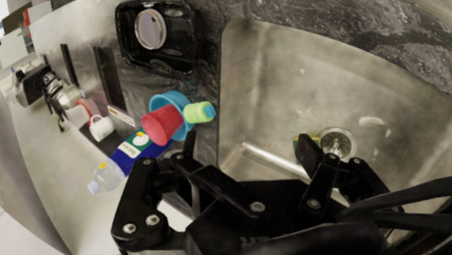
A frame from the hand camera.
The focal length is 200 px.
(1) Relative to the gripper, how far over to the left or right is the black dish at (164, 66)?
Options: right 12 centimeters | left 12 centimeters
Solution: left 12 centimeters
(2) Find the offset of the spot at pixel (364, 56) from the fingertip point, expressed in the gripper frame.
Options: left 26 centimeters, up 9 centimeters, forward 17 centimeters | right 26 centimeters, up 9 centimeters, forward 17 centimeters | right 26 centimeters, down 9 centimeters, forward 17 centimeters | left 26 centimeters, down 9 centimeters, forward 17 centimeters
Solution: right 26 centimeters, up 9 centimeters, forward 17 centimeters
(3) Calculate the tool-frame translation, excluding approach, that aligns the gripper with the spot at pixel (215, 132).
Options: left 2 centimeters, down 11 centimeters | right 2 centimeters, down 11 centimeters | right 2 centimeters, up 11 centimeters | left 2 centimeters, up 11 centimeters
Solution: left 2 centimeters, down 11 centimeters
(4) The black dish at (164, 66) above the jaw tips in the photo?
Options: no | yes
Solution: yes
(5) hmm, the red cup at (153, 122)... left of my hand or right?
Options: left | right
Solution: left
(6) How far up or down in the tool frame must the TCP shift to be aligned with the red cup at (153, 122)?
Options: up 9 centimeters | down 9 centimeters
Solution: down 9 centimeters
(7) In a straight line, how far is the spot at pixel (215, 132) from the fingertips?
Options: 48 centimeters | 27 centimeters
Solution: 27 centimeters
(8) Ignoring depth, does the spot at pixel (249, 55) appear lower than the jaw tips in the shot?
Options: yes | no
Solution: no
